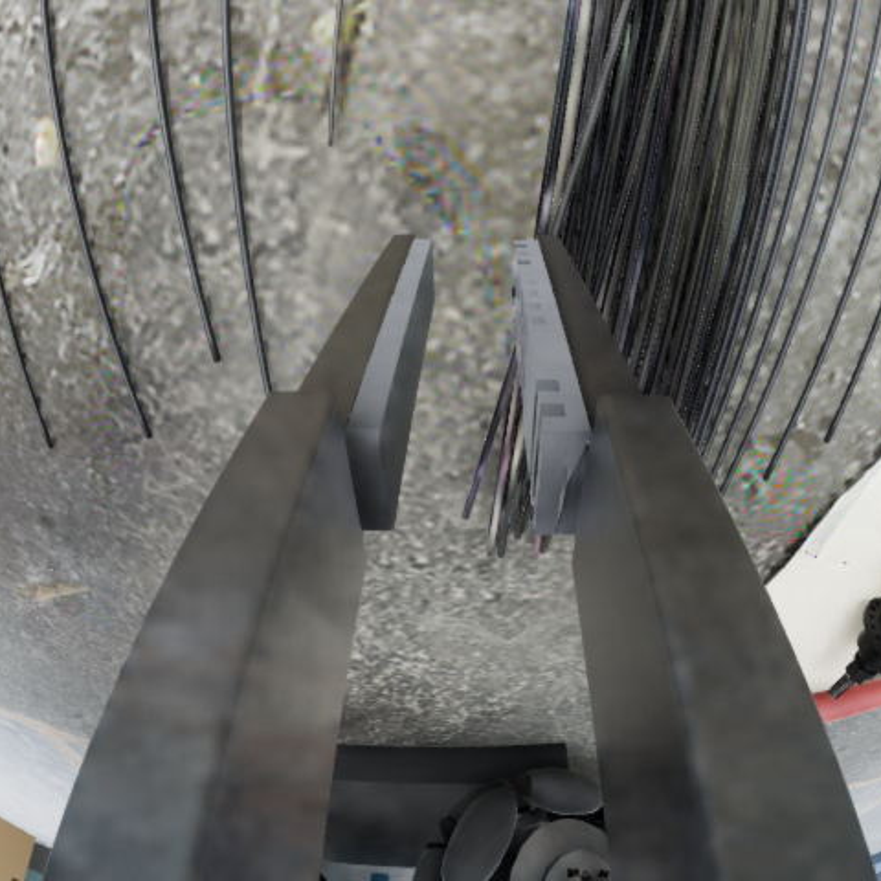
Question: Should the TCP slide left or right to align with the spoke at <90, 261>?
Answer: I'd say left.

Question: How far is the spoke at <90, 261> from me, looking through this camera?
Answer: 4.9 inches, roughly.

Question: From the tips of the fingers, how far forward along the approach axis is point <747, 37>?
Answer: Something like 1.2 inches.

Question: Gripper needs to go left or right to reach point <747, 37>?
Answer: From what I can see, right.

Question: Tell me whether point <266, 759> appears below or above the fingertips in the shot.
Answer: In the shot, point <266, 759> is below the fingertips.

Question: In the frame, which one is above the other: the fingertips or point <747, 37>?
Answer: In the frame, point <747, 37> is above the fingertips.

